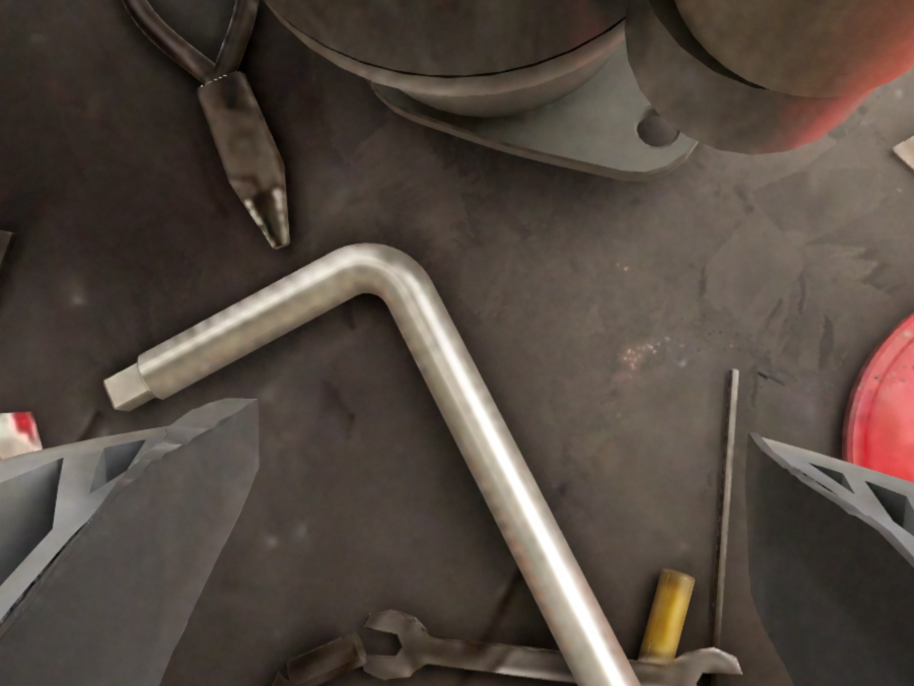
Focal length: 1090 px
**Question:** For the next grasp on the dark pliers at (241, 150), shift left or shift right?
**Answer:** left

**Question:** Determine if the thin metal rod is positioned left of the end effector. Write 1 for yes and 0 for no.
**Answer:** 0

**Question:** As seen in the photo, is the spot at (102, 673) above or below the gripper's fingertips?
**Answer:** below

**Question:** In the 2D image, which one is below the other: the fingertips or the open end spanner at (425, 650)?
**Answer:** the open end spanner at (425, 650)

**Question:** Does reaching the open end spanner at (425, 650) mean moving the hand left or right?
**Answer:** left

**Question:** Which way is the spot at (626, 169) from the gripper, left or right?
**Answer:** right

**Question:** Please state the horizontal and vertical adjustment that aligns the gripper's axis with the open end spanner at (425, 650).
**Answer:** left 1.0 inches and down 6.4 inches

